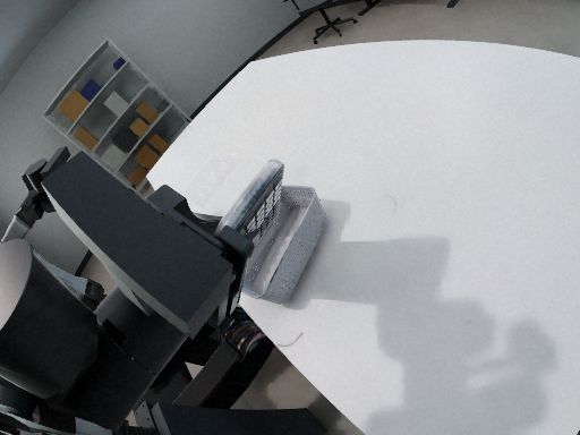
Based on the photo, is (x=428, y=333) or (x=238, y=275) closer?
(x=238, y=275)

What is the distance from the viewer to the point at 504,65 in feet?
1.291

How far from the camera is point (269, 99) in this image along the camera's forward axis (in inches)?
33.50

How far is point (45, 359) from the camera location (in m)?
0.068

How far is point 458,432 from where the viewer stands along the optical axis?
0.626 ft

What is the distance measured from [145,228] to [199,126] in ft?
3.722

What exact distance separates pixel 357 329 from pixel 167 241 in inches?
11.82

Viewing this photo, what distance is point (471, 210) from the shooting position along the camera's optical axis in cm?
31.7

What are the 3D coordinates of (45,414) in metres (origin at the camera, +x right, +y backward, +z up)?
(-0.143, -0.088, -0.115)

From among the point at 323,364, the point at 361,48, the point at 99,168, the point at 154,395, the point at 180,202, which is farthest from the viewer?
the point at 154,395

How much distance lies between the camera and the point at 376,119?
0.515 meters

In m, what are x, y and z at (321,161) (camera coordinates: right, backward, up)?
(0.061, -0.537, 0.110)

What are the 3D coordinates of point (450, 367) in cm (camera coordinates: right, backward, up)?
(17.5, -23.8, -16.4)

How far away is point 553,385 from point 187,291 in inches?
13.63

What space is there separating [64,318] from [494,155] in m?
0.488

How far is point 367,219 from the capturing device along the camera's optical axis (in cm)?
40.7

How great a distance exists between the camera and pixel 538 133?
0.297m

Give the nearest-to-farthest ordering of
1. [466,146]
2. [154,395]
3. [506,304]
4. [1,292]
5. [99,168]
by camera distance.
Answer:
1. [1,292]
2. [99,168]
3. [506,304]
4. [466,146]
5. [154,395]

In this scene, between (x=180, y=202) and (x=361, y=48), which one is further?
(x=361, y=48)

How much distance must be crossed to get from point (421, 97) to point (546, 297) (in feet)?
1.393

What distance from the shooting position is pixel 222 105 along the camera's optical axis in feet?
3.555

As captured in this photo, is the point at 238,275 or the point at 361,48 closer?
the point at 238,275

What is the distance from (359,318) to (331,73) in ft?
2.225
